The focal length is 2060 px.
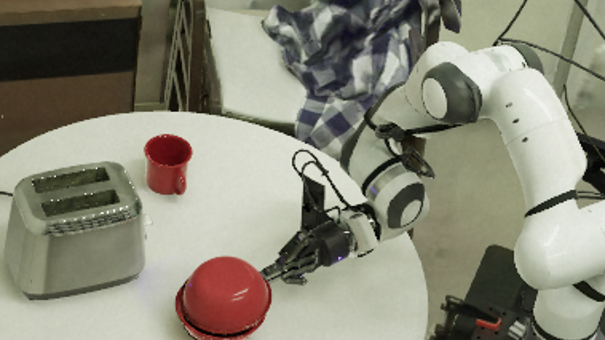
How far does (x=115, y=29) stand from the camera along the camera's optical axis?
4.35 m

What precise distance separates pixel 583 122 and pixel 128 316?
2.00 meters

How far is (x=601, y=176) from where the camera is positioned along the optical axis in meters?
3.67

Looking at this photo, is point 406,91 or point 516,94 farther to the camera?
point 406,91

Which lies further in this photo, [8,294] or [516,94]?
[8,294]

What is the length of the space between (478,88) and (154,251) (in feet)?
2.62

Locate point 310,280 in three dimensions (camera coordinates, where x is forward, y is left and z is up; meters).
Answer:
(3.824, -0.015, -0.204)

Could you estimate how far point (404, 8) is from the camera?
460.8 cm

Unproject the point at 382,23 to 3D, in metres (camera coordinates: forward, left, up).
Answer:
(4.580, -0.178, 0.327)

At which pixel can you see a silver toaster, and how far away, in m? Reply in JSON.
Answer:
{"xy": [75, 248], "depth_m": 3.635}

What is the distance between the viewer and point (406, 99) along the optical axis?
353.1cm

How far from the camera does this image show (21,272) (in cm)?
366.8

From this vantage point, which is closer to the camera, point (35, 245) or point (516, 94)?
point (516, 94)

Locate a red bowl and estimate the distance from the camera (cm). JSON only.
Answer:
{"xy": [214, 299], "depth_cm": 359.5}

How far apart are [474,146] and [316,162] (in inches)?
62.78

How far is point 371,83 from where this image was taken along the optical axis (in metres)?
4.47

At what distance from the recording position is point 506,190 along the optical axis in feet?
16.89

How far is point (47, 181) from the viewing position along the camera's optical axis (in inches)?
144.81

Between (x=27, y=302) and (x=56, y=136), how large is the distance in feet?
1.45

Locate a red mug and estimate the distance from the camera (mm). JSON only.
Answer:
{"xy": [171, 181], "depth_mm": 3914}
